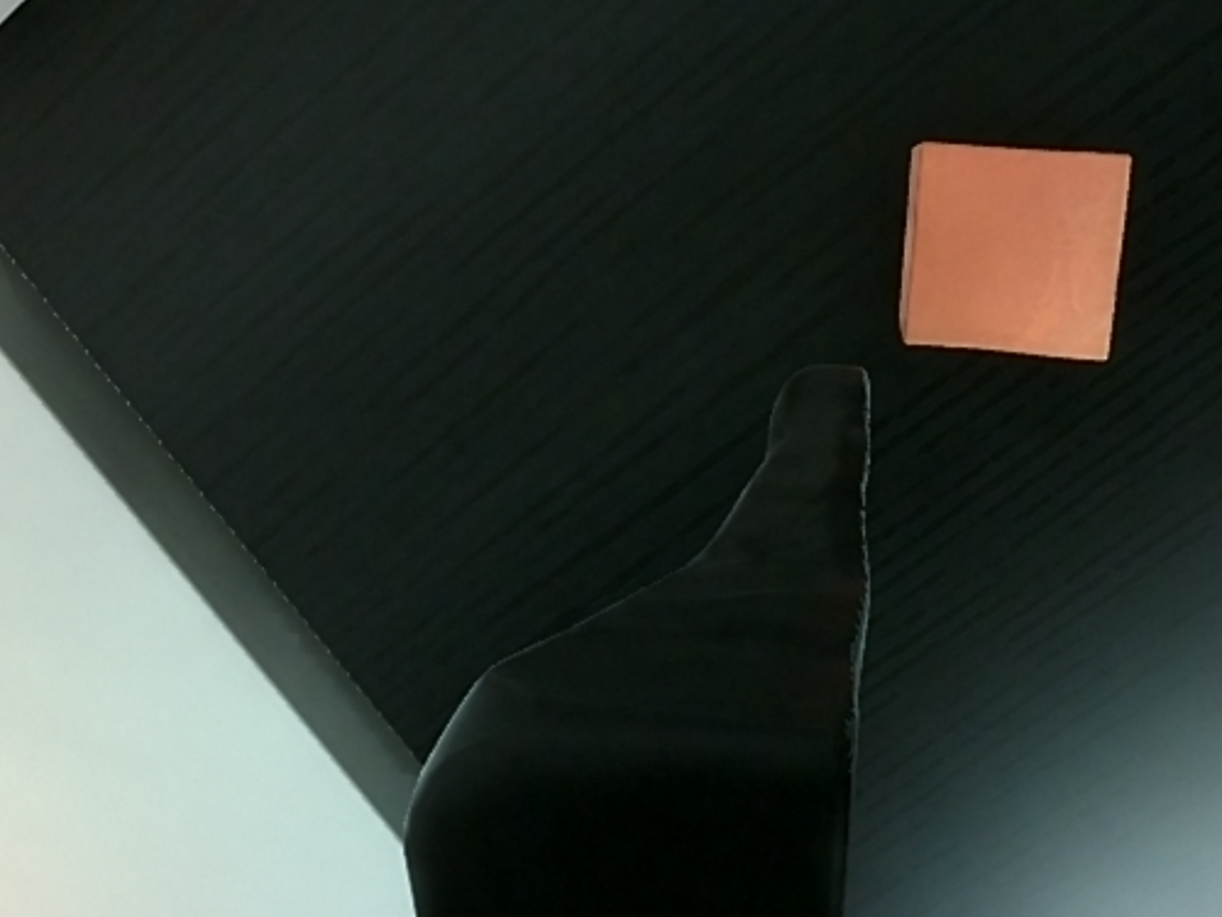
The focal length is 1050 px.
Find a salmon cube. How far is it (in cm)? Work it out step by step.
Position in the image: (1052, 235)
Endpoints: (904, 241), (1119, 258)
Apparent size = √((1119 − 904)² + (258 − 241)²) = 216 px
True size ≈ 3.6 cm
Depth = focal length × true size / apparent size = 1050 × 3.6 / 216 = 17.5 cm
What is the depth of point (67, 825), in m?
0.240
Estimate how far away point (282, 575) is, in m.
0.235
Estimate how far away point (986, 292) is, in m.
0.177
